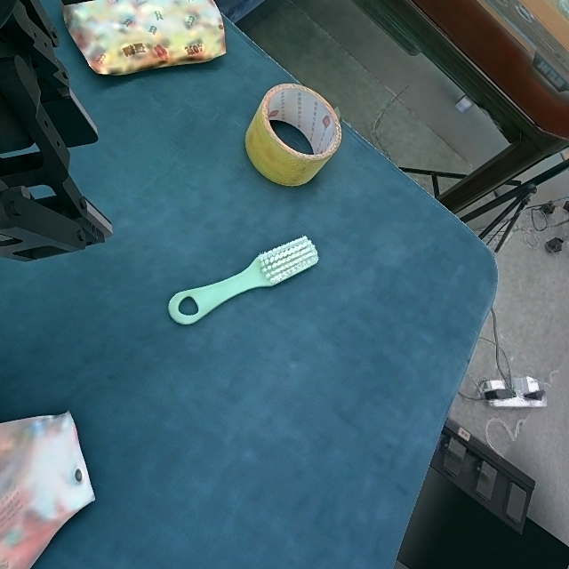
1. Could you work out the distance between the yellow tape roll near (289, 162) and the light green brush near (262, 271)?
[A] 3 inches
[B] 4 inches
[B]
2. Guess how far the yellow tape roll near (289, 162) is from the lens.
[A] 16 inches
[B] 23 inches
[A]
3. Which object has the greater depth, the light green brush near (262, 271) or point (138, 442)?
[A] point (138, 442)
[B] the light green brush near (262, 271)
[B]
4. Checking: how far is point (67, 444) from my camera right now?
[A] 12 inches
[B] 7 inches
[A]
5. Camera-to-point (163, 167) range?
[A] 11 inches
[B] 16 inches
[B]
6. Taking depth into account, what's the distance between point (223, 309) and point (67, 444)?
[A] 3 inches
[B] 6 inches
[B]
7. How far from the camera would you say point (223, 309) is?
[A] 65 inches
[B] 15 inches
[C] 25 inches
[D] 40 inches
[B]
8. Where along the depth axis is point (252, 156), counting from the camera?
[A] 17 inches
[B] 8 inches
[A]
